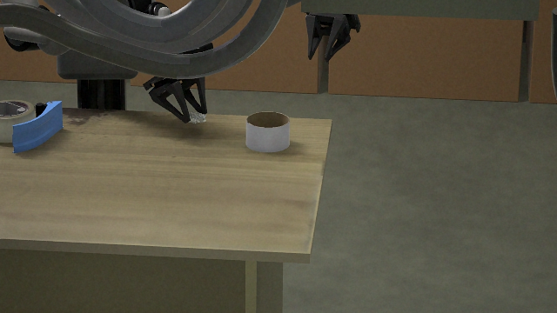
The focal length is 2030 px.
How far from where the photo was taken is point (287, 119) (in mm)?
3712

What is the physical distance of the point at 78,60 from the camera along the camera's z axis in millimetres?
4156

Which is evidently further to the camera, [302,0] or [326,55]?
[326,55]

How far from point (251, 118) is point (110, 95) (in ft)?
2.24

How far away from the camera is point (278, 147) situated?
3681mm

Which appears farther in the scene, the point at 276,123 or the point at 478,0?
the point at 276,123

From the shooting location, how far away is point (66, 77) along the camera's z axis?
417.5 centimetres

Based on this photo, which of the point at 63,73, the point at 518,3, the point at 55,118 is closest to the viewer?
the point at 518,3

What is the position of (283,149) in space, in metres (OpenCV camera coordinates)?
(0.009, -0.013, 3.690)

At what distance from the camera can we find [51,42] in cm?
386.4

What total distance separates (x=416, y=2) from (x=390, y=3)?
2.9cm

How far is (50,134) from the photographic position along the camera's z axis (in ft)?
12.24

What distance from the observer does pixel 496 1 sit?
7.299 feet

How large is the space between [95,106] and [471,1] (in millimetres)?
2195

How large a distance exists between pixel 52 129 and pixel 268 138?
1.321 ft

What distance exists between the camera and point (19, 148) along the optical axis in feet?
12.01

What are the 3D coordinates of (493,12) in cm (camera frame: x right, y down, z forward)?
(23.6, -15.8, 223.0)
